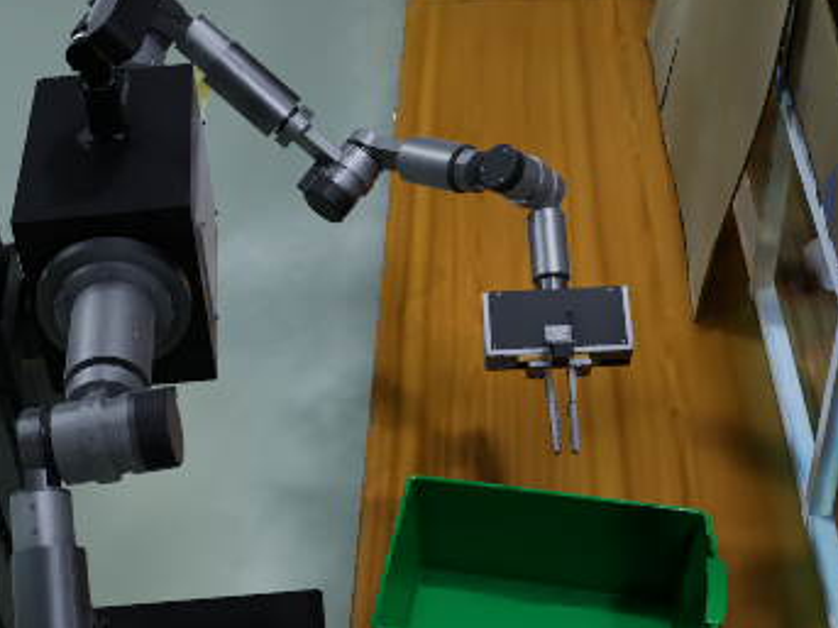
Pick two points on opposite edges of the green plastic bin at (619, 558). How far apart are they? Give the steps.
Actual span ≈ 34.6 cm
Edges: (386, 556), (725, 605)
Span in pixels = sqrt((725 - 386)^2 + (605 - 556)^2) = 343 px
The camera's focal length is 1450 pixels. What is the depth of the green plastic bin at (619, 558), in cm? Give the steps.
Depth = focal length * actual span / span in pixels = 1450 * 34.6 / 343 = 146.3 cm
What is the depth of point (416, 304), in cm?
211.4
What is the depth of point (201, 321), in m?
1.518
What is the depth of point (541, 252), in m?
1.648
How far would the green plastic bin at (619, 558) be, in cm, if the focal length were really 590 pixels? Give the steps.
Depth = focal length * actual span / span in pixels = 590 * 34.6 / 343 = 59.5 cm
